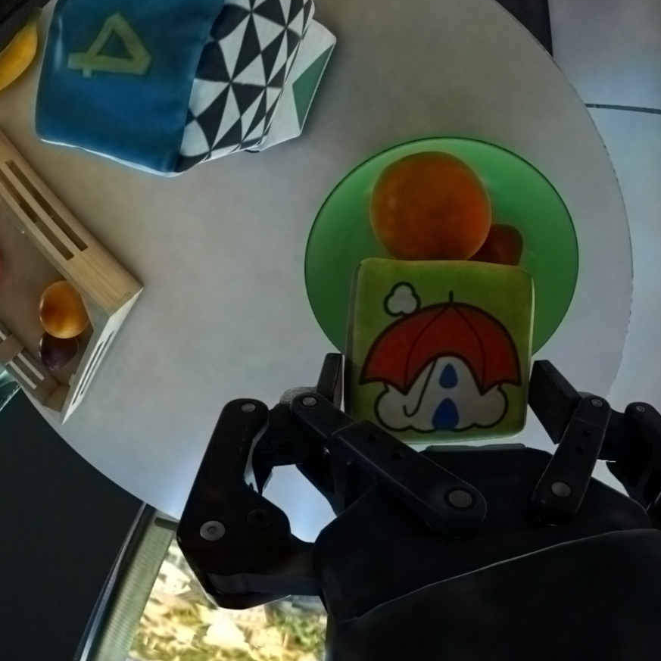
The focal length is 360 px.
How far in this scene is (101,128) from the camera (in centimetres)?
9.0

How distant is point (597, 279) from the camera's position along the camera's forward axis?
0.245 meters

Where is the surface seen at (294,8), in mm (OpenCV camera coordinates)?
(-15, -117, 96)

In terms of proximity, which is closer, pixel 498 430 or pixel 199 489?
pixel 199 489

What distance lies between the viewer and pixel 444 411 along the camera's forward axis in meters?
0.140

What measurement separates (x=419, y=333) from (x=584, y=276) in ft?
0.685

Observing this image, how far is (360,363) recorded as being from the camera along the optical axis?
144 millimetres

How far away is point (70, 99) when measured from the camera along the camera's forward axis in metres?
0.085

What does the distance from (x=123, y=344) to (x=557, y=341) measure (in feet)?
1.498

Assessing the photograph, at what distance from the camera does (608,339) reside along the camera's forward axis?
0.274 metres

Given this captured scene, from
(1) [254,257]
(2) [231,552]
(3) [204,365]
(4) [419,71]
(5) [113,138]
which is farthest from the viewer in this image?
(3) [204,365]

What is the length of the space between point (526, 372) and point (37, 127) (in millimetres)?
224

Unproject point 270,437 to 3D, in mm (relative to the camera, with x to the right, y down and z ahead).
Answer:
(-18, 32, 106)

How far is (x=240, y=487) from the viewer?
0.076m

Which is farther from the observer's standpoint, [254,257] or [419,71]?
[254,257]

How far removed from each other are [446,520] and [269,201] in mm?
249

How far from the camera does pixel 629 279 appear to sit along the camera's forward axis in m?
0.238
